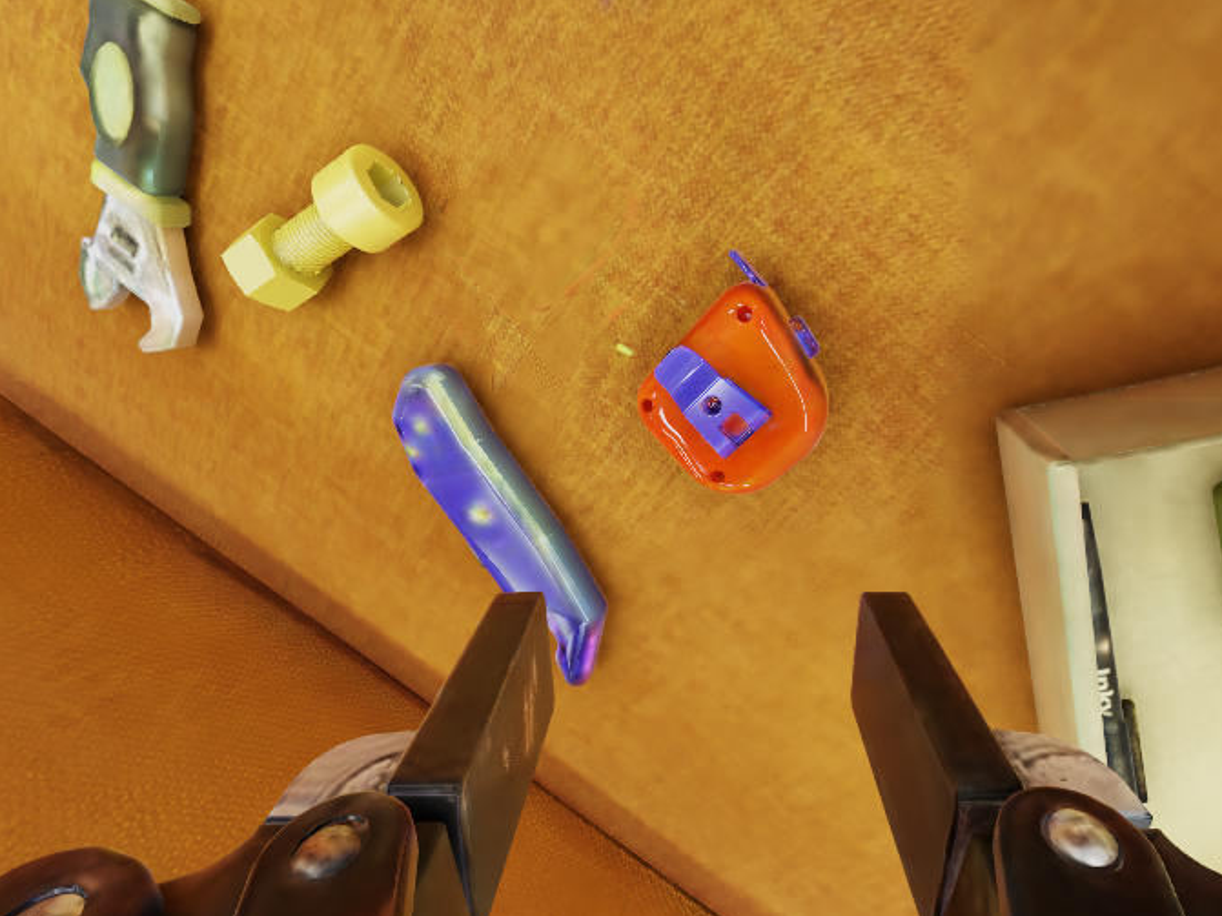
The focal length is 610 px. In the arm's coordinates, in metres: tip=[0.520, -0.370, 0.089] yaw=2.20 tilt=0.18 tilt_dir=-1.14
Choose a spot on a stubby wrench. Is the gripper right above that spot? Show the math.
Stubby wrench: at (137, 130)
Where the gripper would land: (749, 468)
Error right in the image ~ -0.213 m
Error up in the image ~ 0.102 m
Image right, in the arm's axes = (cos(yaw), sin(yaw)) = (cos(2.20), sin(2.20)) = (-0.589, 0.808)
Image up, in the arm's axes = (-sin(yaw), cos(yaw)) = (-0.808, -0.589)
Move = error right * image right + error up * image up = -0.213 * (-0.589, 0.808) + 0.102 * (-0.808, -0.589) = (0.043, -0.232) m
New position = tip + move = (0.520, -0.370) + (0.043, -0.232) = (0.563, -0.602) m
Length of the move = sqrt(0.043**2 + (-0.232)**2) = 0.236 m
Lined up (within 0.02 m)? 0.236 >= 0.02, so no
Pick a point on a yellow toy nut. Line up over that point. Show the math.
Yellow toy nut: at (266, 270)
Where the gripper would land: (749, 468)
Error right in the image ~ -0.166 m
Error up in the image ~ 0.057 m
Image right, in the arm's axes = (cos(yaw), sin(yaw)) = (cos(2.20), sin(2.20)) = (-0.589, 0.808)
Image up, in the arm's axes = (-sin(yaw), cos(yaw)) = (-0.808, -0.589)
Move = error right * image right + error up * image up = -0.166 * (-0.589, 0.808) + 0.057 * (-0.808, -0.589) = (0.052, -0.168) m
New position = tip + move = (0.520, -0.370) + (0.052, -0.168) = (0.572, -0.538) m
Length of the move = sqrt(0.052**2 + (-0.168)**2) = 0.176 m
Lined up to begin with (within 0.02 m)? 0.176 >= 0.02, so no
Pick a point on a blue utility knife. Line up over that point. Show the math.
Blue utility knife: at (510, 539)
Where the gripper would land: (749, 468)
Error right in the image ~ -0.092 m
Error up in the image ~ -0.041 m
Image right, in the arm's axes = (cos(yaw), sin(yaw)) = (cos(2.20), sin(2.20)) = (-0.589, 0.808)
Image up, in the arm's axes = (-sin(yaw), cos(yaw)) = (-0.808, -0.589)
Move = error right * image right + error up * image up = -0.092 * (-0.589, 0.808) + (-0.041) * (-0.808, -0.589) = (0.087, -0.050) m
New position = tip + move = (0.520, -0.370) + (0.087, -0.050) = (0.607, -0.420) m
Length of the move = sqrt(0.087**2 + (-0.050)**2) = 0.100 m
Lined up to begin with (within 0.02 m)? 0.100 >= 0.02, so no
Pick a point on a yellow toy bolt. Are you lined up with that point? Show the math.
Yellow toy bolt: at (343, 204)
Where the gripper would land: (749, 468)
Error right in the image ~ -0.130 m
Error up in the image ~ 0.077 m
Image right, in the arm's axes = (cos(yaw), sin(yaw)) = (cos(2.20), sin(2.20)) = (-0.589, 0.808)
Image up, in the arm's axes = (-sin(yaw), cos(yaw)) = (-0.808, -0.589)
Move = error right * image right + error up * image up = -0.130 * (-0.589, 0.808) + 0.077 * (-0.808, -0.589) = (0.014, -0.150) m
New position = tip + move = (0.520, -0.370) + (0.014, -0.150) = (0.534, -0.520) m
Length of the move = sqrt(0.014**2 + (-0.150)**2) = 0.151 m
Lined up (within 0.02 m)? 0.151 >= 0.02, so no
